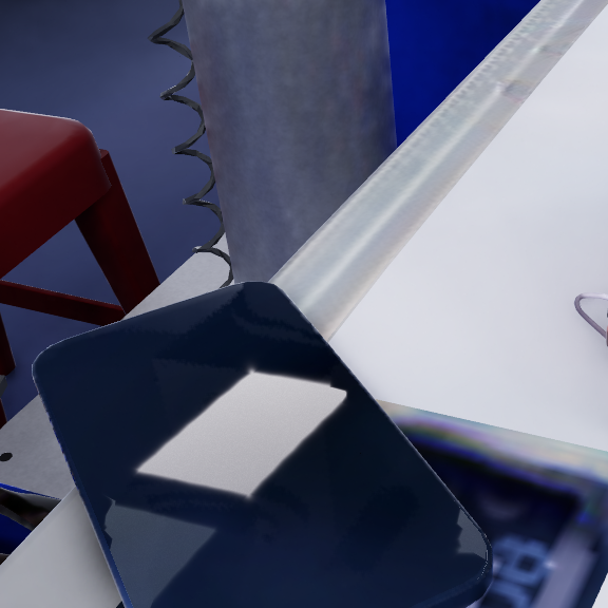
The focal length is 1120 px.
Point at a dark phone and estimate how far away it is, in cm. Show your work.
Pixel: (214, 402)
Edge pixels: (98, 540), (393, 422)
Apparent size = sqrt((393 - 98)^2 + (540 - 422)^2) = 318 px
Actual size ≈ 8.3 cm
Depth = focal length * actual size / apparent size = 1120 * 8.3 / 318 = 29.2 cm
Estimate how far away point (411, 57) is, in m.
1.520
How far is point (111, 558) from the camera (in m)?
0.273
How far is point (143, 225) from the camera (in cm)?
196.9
